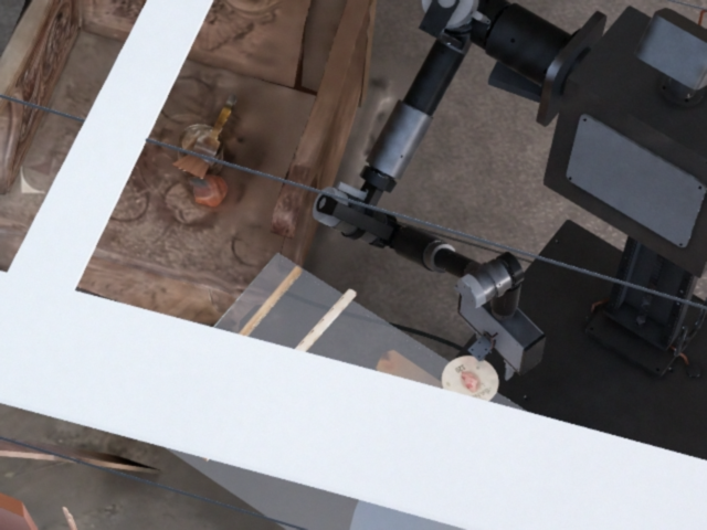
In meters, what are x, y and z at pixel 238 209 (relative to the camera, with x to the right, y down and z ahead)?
(-0.222, -0.107, 4.242)

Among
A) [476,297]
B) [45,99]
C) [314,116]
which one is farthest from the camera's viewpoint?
[45,99]

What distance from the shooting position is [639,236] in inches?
137.95

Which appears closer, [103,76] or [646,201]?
[646,201]

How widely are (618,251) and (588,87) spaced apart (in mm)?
1051

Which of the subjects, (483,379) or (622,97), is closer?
(622,97)

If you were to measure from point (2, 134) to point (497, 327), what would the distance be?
1195 millimetres

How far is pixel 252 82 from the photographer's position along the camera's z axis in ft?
14.46

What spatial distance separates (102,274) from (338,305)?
2.387ft

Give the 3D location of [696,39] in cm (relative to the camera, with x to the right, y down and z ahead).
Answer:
(48.5, -32.0, 312.7)

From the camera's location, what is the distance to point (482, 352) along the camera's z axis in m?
3.52

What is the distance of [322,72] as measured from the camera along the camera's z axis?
4.38 metres

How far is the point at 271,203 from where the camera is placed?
13.954 feet

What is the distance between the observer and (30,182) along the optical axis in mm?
4249

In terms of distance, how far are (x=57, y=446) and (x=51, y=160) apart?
619 millimetres

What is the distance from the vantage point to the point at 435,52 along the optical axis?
11.693 feet

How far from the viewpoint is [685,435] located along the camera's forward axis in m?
4.12
